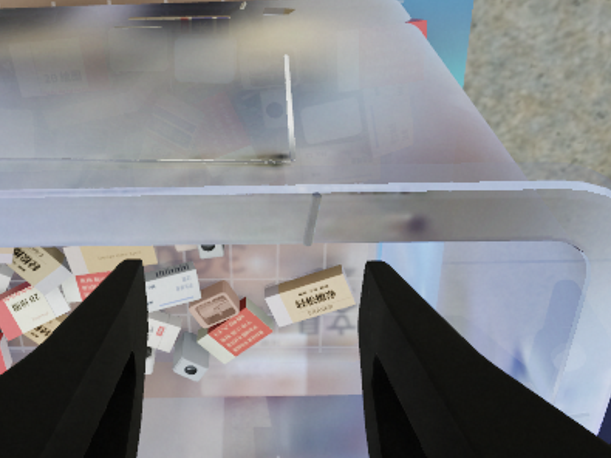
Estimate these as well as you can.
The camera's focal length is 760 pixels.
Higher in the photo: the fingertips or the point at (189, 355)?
the fingertips
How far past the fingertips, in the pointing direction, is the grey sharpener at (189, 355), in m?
0.243m
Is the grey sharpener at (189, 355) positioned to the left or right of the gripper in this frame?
left
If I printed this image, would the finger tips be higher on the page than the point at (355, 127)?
no
